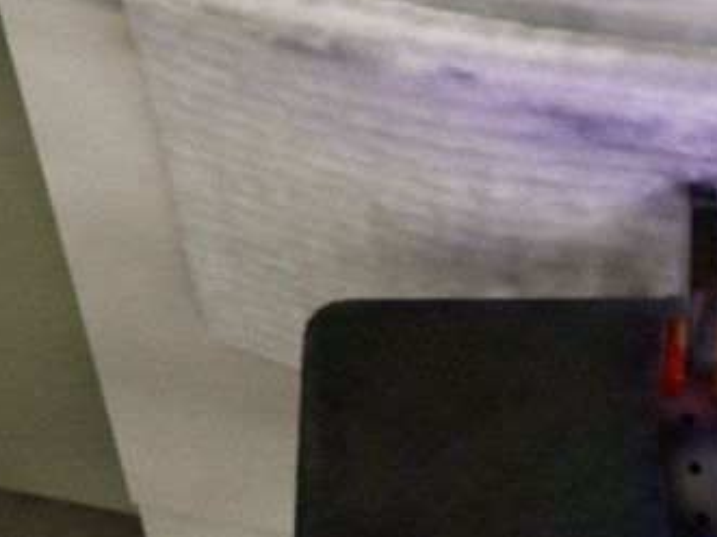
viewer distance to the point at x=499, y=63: 696mm.
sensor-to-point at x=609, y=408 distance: 711mm.
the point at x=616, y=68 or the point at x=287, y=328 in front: The point at x=616, y=68.
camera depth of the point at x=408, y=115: 740mm.
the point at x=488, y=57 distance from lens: 698mm.
